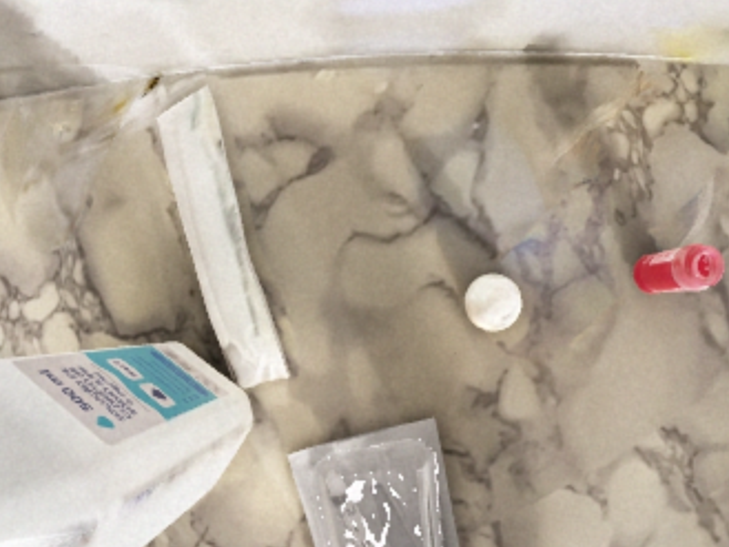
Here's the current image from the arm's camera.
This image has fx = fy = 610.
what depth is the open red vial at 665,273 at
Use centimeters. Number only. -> 23.1
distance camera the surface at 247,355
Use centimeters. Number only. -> 27.4
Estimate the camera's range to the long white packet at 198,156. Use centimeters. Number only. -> 28.0
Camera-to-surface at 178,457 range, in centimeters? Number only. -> 17.8
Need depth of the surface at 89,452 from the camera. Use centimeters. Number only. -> 13.1
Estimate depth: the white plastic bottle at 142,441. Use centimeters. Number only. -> 15.8
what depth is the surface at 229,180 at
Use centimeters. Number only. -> 28.3
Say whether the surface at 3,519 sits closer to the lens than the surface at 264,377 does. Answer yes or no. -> Yes
